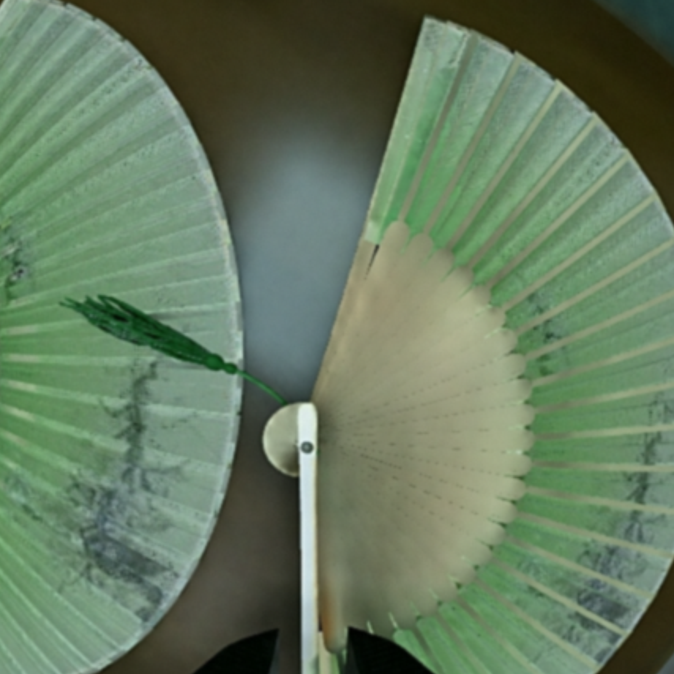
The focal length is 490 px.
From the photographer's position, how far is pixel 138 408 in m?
0.177

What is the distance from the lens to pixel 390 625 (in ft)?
0.563

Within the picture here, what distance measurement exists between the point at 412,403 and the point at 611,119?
165 mm

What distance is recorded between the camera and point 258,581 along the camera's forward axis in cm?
18.3

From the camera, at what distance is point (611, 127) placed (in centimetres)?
19.2

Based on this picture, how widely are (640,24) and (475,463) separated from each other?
24.5 cm

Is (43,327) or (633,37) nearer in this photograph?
(43,327)

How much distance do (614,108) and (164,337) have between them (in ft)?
0.745

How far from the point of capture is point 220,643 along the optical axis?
0.182 metres

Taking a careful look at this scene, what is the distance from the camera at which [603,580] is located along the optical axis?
18.2cm

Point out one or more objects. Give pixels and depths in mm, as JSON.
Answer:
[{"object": "green folding fan", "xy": [411, 431], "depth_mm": 178}]

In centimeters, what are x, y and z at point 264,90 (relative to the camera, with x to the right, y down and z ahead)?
(-3.0, -10.5, 18.9)

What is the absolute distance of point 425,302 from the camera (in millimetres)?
182

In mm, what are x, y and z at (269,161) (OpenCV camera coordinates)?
(-27, -71, 188)

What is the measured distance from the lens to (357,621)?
6.70 inches

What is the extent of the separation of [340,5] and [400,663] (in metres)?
0.256
